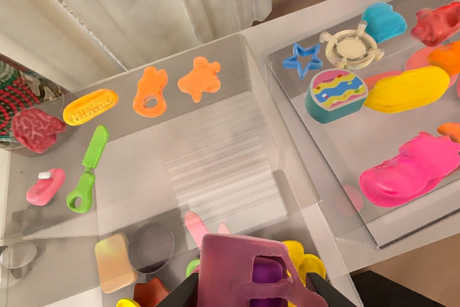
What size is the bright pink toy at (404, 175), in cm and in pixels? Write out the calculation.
True size ≈ 8.8 cm
Edges: (369, 200), (452, 141)
Size in the image = sqrt((452 - 369)^2 + (200 - 141)^2) = 102 px
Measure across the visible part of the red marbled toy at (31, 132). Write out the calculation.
True size ≈ 4.3 cm
Edges: (23, 144), (46, 113)
Size in the image = sqrt((46 - 23)^2 + (144 - 113)^2) = 39 px
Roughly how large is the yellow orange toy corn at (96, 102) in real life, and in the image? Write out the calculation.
True size ≈ 6.7 cm
Edges: (64, 119), (115, 93)
Size in the image = sqrt((115 - 64)^2 + (119 - 93)^2) = 57 px
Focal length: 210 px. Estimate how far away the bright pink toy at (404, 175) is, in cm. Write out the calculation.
Distance from the camera = focal length * true size / size in the image = 210 * 8.8 / 102 = 18.1 cm
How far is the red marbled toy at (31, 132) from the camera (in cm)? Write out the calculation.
Distance from the camera = focal length * true size / size in the image = 210 * 4.3 / 39 = 23.2 cm
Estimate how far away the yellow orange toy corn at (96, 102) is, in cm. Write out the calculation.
Distance from the camera = focal length * true size / size in the image = 210 * 6.7 / 57 = 24.7 cm
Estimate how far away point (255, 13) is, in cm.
99.5
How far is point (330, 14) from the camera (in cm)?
42.6
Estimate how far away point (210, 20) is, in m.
0.81
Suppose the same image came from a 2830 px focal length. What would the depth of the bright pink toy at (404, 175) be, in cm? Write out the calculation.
Distance from the camera = focal length * true size / size in the image = 2830 * 8.8 / 102 = 244.2 cm
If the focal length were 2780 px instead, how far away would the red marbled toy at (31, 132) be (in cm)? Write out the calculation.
Distance from the camera = focal length * true size / size in the image = 2780 * 4.3 / 39 = 306.5 cm
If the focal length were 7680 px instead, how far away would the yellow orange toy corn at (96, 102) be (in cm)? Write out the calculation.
Distance from the camera = focal length * true size / size in the image = 7680 * 6.7 / 57 = 902.7 cm
